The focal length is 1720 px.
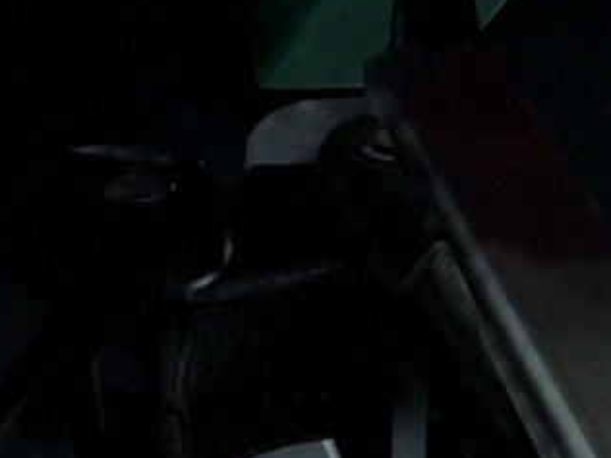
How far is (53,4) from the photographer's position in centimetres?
23.8

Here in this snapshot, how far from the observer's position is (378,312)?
4.39 inches

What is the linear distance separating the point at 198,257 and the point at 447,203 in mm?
22

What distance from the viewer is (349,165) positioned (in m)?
0.12

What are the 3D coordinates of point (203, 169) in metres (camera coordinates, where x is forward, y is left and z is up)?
(0.122, 0.007, 0.004)

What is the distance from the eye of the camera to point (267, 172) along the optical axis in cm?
13.1

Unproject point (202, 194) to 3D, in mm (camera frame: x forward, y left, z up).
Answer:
(119, 7, 2)

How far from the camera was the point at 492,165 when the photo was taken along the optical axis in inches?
4.27

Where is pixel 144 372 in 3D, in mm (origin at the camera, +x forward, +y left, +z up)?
(121, 11, -10)

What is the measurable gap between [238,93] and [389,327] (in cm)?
15.2

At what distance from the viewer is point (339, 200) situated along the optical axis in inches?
4.68

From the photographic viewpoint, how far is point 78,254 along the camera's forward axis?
11.3cm

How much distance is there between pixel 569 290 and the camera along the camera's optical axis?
93 millimetres

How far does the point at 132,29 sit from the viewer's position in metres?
0.25

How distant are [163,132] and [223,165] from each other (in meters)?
0.01
